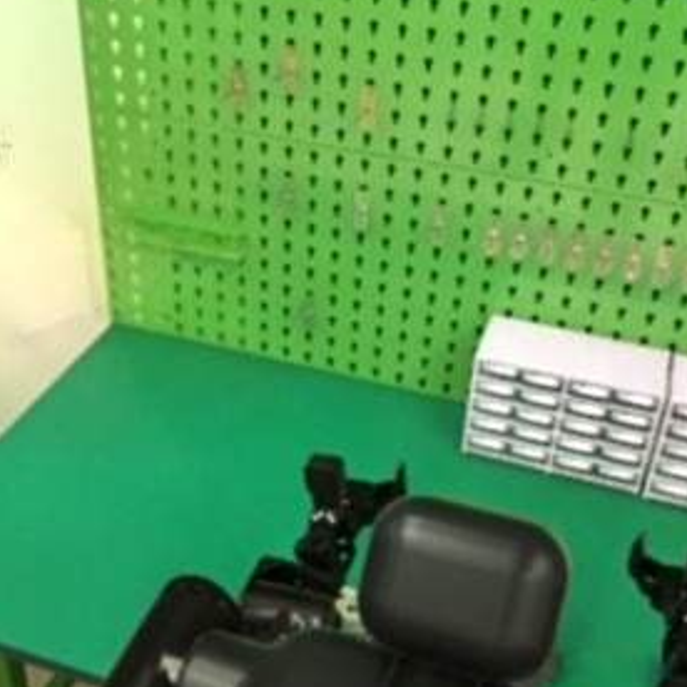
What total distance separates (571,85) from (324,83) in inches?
16.87

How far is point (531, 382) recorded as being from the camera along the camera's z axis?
1.814 meters

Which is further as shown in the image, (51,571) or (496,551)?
(51,571)

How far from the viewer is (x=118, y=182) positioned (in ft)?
6.794

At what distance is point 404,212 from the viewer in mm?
1899

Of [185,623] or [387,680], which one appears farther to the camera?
[185,623]

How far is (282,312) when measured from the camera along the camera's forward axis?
210.8cm

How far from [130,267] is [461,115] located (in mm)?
809

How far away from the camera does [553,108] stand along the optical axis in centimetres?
171.3

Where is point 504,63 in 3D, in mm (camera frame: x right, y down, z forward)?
(265, -462, 1700)

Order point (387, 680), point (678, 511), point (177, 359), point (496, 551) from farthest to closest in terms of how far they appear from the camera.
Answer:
point (177, 359), point (678, 511), point (387, 680), point (496, 551)

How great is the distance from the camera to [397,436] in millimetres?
1976

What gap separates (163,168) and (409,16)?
0.594m

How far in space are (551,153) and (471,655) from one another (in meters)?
1.202

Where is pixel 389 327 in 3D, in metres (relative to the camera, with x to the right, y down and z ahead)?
(0.092, -0.032, 2.042)

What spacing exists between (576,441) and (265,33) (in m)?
0.918

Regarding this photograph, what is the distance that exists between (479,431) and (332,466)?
0.674 m

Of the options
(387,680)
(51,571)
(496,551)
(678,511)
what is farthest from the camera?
(678,511)

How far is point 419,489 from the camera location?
6.076 ft

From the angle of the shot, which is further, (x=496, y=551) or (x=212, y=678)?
(x=212, y=678)

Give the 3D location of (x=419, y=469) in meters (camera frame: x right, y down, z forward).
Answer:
(0.141, 0.235, 1.899)

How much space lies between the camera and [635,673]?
1530 millimetres

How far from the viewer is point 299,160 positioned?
1.911m
